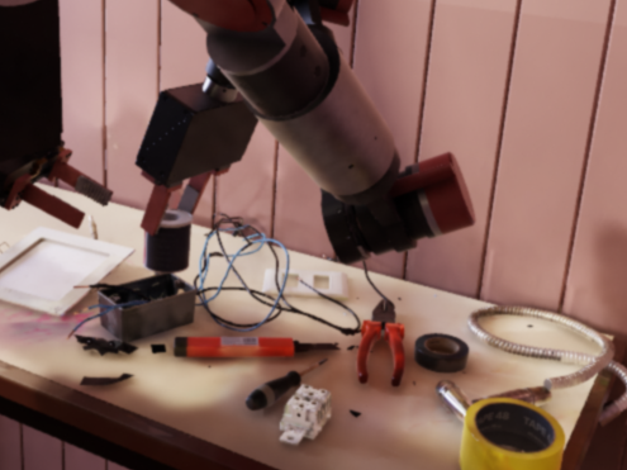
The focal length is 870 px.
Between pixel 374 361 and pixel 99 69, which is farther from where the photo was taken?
pixel 99 69

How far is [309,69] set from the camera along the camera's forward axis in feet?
1.628

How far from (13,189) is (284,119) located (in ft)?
1.654

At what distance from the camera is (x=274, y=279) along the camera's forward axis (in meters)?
1.243

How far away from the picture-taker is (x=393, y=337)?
1080mm

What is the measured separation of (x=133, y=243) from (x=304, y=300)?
314mm

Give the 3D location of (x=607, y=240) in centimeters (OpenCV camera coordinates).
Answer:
(37.9, 0.6, 112.7)

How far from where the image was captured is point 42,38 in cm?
65.3

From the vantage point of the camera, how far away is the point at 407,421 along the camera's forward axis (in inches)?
37.25

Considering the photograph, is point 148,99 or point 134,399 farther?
point 148,99

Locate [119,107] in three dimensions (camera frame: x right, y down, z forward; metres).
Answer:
(-0.323, -0.213, 1.450)

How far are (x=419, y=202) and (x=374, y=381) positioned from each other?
0.386 meters

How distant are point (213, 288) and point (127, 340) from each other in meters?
0.149

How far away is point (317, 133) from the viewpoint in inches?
21.07

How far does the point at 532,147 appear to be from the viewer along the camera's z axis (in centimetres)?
113.7

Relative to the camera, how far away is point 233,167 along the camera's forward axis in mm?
1375

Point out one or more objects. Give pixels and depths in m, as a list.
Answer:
- silver flexible hose (570, 356): 1.079 m
- white switch terminal block (294, 422): 0.909 m
- white square led panel light (55, 259): 1.228 m
- red utility knife (200, 351): 1.039 m
